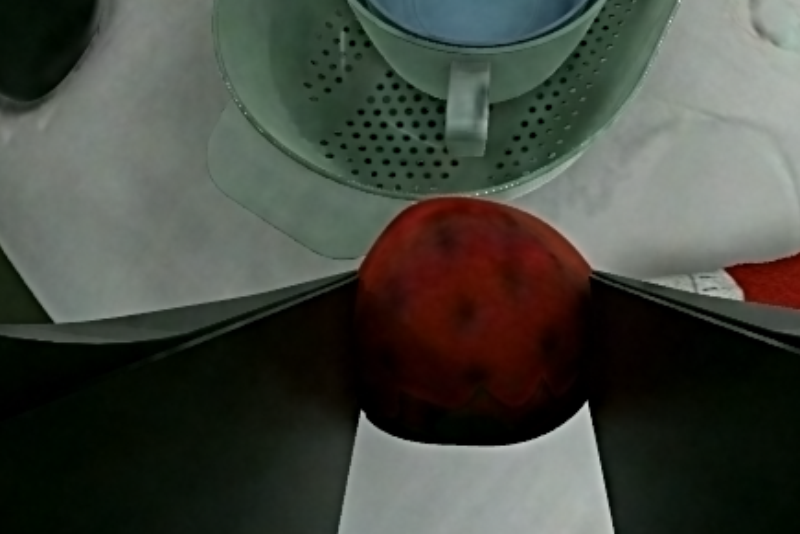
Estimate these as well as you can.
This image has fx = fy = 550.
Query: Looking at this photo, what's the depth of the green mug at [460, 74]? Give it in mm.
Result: 210 mm
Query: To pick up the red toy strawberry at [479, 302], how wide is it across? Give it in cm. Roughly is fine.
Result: 4 cm
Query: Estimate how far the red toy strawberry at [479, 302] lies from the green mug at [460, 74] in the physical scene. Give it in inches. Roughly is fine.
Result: 6 in
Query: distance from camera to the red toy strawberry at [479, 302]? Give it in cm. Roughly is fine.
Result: 8 cm
